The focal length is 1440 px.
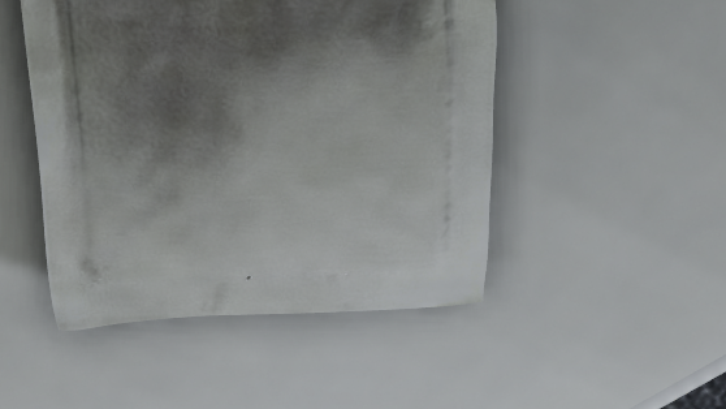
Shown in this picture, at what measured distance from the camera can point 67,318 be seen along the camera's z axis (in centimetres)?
20.7

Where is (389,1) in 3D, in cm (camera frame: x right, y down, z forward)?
(0.4, -2.7, 19.3)

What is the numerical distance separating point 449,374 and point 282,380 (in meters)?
0.026

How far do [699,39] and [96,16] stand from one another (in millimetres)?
84

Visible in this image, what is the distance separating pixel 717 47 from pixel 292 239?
66 mm

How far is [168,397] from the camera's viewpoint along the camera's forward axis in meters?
0.225

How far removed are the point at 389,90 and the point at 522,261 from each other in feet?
0.120

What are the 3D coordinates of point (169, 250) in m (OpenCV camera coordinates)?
(-0.028, 0.007, 0.208)

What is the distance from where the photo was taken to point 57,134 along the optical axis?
0.645 ft

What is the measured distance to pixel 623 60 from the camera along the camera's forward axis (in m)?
0.206

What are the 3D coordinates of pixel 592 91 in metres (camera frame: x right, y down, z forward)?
(0.033, -0.016, 0.208)

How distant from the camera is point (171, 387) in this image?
0.224 meters

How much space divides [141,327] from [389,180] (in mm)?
46

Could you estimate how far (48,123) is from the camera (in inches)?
7.69

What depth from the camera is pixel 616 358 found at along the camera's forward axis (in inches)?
8.91

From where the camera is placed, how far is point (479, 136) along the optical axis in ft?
0.670

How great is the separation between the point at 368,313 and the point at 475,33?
4.8 cm

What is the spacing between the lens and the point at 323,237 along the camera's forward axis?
209 millimetres
